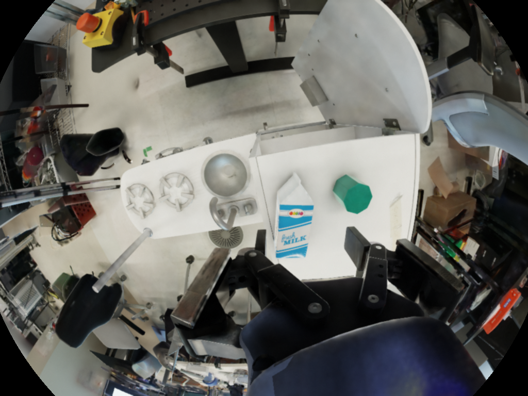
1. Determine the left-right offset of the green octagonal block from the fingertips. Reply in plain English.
The left/right gap between the gripper fingers and the green octagonal block measures 7.0 cm right.
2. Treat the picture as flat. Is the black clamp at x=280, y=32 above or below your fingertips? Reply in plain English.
The black clamp at x=280, y=32 appears above the fingertips in the picture.
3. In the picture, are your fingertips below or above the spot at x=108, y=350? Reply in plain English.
The fingertips appear above the spot at x=108, y=350 in the picture.
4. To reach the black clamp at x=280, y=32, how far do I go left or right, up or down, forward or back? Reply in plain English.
To touch the black clamp at x=280, y=32, the robot must shift its gripper 1.2 cm left, 30.4 cm up and 21.2 cm forward.
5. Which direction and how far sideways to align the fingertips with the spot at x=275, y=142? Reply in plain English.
For the fingers to line up with the spot at x=275, y=142, the hand should shift 2.1 cm left.
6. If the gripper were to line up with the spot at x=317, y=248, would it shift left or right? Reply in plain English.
In this image, the spot at x=317, y=248 sits on the gripper's right.
